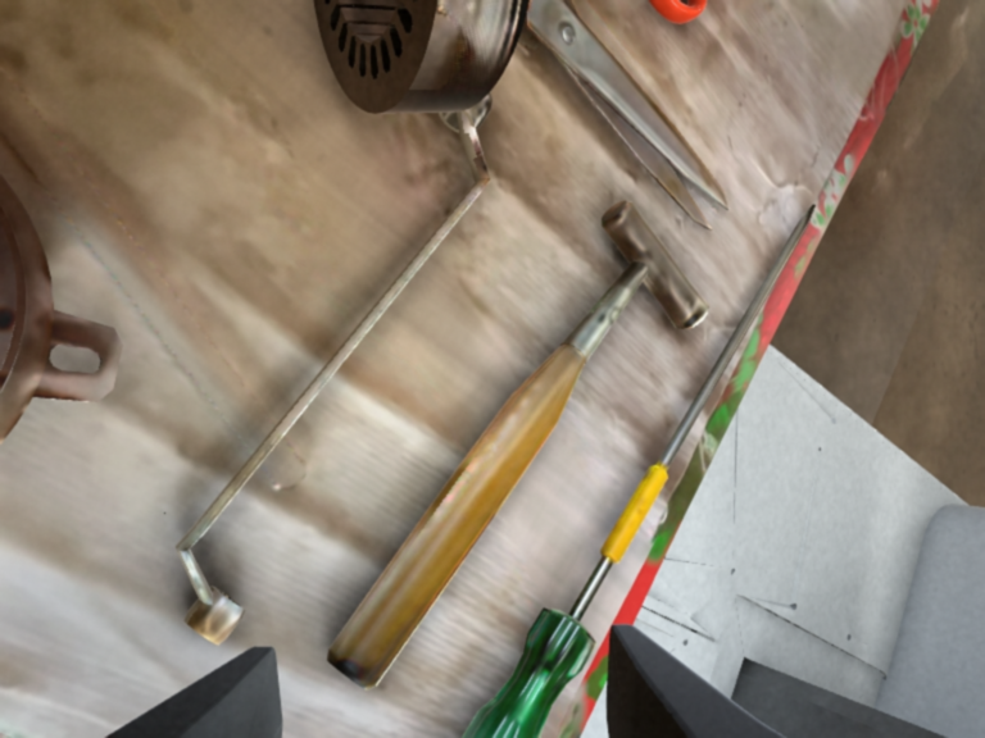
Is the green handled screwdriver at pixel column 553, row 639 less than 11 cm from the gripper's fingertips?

no

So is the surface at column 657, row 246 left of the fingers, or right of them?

Going by the photo, right.

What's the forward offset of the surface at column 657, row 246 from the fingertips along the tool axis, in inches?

Close to 10 in.

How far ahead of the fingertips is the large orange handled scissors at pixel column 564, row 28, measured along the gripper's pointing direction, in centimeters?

Around 26 cm to go.

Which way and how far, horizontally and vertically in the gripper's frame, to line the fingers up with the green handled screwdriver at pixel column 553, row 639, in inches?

Aligning the claw with the green handled screwdriver at pixel column 553, row 639 in the gripper's frame takes 1 in to the right and 5 in down.

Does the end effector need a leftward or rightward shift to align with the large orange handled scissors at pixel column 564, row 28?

It's right for the large orange handled scissors at pixel column 564, row 28.

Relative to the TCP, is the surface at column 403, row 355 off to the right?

no

